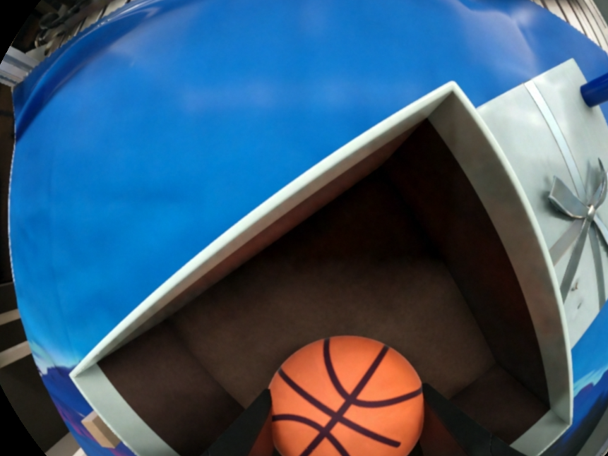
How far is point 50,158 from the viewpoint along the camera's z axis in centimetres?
12.9

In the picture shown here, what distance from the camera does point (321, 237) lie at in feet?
0.364

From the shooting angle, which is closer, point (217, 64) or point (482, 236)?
point (482, 236)

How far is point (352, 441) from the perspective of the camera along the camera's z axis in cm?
4.9

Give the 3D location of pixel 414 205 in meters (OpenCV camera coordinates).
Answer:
(0.047, -0.010, 0.100)

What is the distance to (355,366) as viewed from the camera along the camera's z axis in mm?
66

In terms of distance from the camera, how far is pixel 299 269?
0.112 meters

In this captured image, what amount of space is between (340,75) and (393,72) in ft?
0.093

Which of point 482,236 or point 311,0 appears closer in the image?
point 482,236

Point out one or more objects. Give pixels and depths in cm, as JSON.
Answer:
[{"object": "small orange basketball", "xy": [339, 396], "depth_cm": 5.8}]

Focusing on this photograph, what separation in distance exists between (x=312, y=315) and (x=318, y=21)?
0.158 m

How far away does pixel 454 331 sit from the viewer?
0.352 feet

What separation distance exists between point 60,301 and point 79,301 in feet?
0.119

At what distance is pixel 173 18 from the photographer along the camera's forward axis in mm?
115

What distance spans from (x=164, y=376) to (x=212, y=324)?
0.127 feet

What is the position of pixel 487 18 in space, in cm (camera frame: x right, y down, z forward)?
(12.5, -14.9, 9.5)

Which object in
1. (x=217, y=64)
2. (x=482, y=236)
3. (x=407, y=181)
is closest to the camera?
(x=482, y=236)

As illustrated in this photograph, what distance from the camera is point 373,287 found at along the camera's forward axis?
0.361ft
